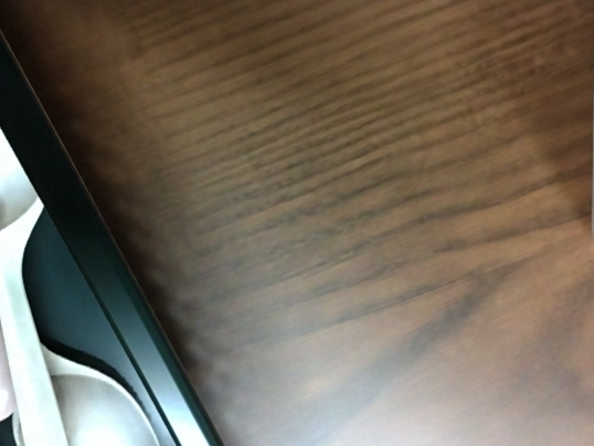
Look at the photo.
estimated 3D distance, the surface at x=388, y=49 to the surface at x=130, y=142: 0.082 m
the surface at x=448, y=410 distance from viewpoint: 0.247 m
range to the surface at x=233, y=279: 0.233 m
estimated depth of the surface at x=388, y=49: 0.229 m
d(the surface at x=448, y=410, the surface at x=512, y=407): 0.022 m
3D dist the surface at x=575, y=167 to the surface at x=113, y=346: 0.153 m
camera depth of the surface at x=130, y=142: 0.224 m
